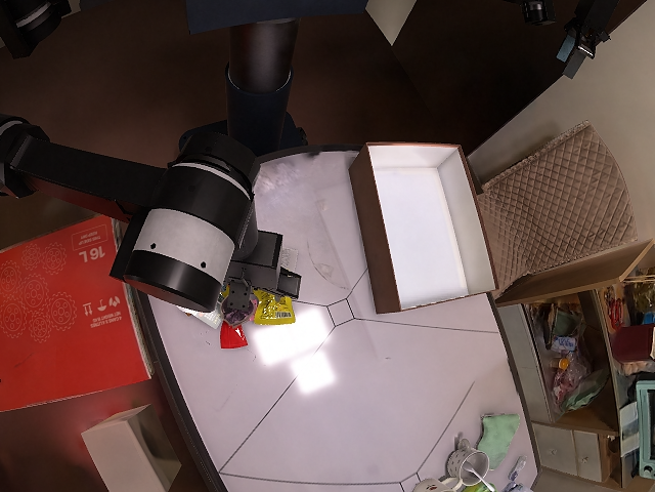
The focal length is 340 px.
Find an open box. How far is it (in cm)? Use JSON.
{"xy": [436, 199], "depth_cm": 80.5}
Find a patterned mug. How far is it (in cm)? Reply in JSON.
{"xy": [457, 460], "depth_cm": 60.3}
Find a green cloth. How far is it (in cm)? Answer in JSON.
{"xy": [491, 432], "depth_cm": 65.8}
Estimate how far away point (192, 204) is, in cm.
17.2
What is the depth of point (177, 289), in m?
0.160
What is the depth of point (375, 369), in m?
0.668
